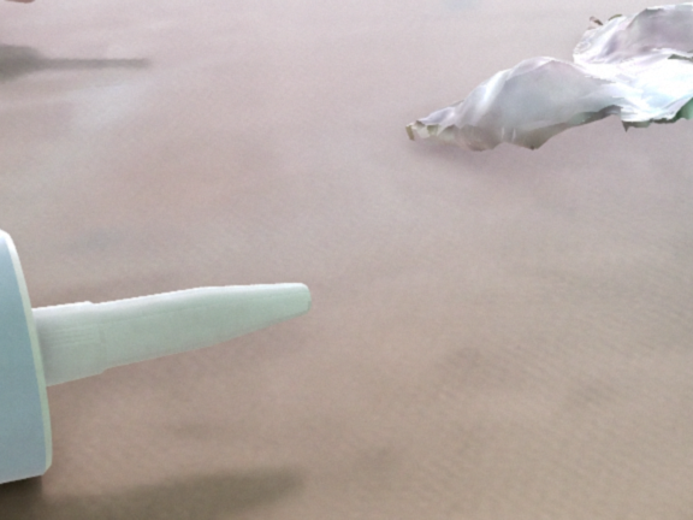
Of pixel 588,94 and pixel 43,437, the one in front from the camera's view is pixel 43,437.
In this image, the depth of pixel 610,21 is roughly 19.5 inches.
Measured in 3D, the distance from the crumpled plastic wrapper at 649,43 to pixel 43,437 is 9.4 inches.
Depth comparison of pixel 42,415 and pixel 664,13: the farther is pixel 664,13.
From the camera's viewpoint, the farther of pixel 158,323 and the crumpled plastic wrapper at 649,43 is the crumpled plastic wrapper at 649,43.
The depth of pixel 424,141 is 17.1 inches.
